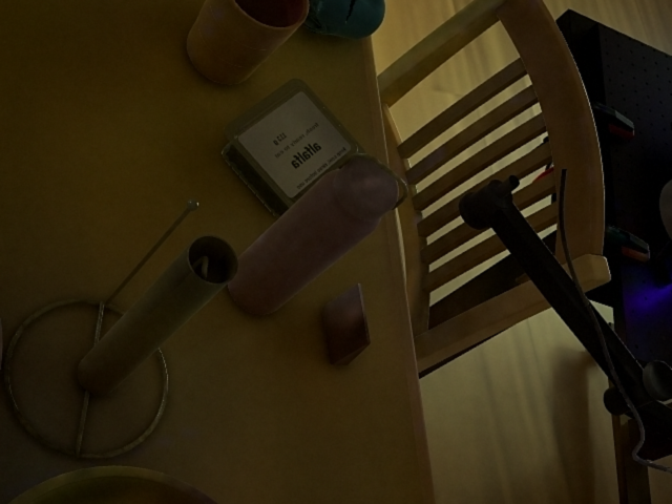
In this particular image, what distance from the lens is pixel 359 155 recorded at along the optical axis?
93.6cm

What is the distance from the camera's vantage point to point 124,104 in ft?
3.814

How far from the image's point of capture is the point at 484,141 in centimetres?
254.2

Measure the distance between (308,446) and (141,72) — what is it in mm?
457

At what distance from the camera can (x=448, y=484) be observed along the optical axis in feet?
6.812

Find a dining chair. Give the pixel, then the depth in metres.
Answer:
(583, 202), 1.333 metres

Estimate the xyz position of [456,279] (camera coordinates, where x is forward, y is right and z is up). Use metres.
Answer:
(2.310, 0.263, -0.061)

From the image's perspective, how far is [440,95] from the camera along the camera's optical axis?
2.532 m

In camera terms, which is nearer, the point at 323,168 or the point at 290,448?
the point at 290,448

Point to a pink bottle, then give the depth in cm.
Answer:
(284, 254), 103.2 cm

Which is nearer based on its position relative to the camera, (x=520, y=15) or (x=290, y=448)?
(x=290, y=448)

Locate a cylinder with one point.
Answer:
(219, 260)

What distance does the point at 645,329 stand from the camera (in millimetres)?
1354

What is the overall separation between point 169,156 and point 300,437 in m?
0.338

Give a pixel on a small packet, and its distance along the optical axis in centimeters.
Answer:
(347, 340), 113.2 centimeters

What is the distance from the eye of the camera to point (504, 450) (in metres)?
2.180

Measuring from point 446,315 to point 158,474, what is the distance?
98.3 cm

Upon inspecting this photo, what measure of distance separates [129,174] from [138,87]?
4.50 inches

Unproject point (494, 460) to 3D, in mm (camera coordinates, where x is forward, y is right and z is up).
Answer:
(2157, 323, -426)

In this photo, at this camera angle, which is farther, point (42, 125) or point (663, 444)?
point (663, 444)

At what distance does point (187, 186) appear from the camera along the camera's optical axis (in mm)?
1159
